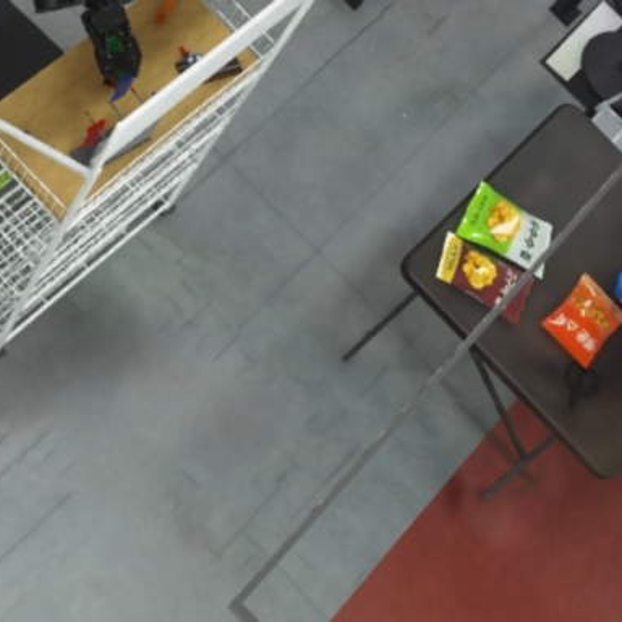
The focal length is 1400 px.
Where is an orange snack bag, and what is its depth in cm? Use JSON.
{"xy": [582, 332], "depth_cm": 355.0}
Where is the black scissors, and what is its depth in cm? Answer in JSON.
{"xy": [580, 379], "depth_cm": 353.7}
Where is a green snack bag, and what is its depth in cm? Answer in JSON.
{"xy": [498, 214], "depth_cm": 359.6}
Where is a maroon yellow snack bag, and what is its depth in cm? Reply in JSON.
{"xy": [478, 271], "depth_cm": 351.3}
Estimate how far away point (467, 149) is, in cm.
459.0
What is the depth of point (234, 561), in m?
3.88
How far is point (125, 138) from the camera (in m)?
2.72
